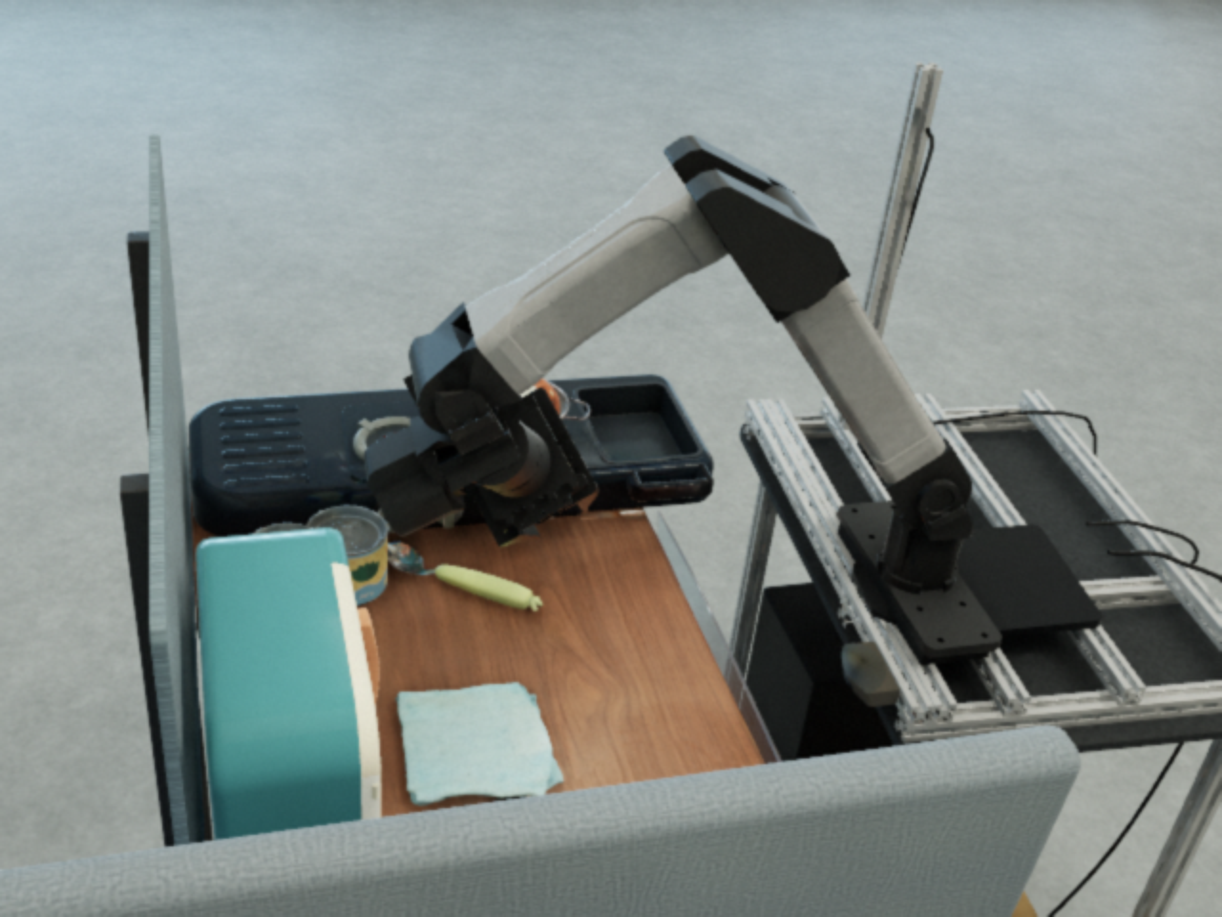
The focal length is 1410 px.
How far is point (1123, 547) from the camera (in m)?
1.397
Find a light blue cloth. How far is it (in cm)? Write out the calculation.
Position in the image: (487, 747)
Endpoints: (404, 749), (547, 737)
Size in pixels = √((547 − 404)² + (749 − 737)²) = 144 px
Actual size ≈ 10.5 cm
Depth = focal length × actual size / size in pixels = 1410 × 10.5 / 144 = 102.8 cm
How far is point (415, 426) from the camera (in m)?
1.045
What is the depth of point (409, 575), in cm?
120.3
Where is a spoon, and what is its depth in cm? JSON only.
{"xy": [457, 577], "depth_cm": 118.7}
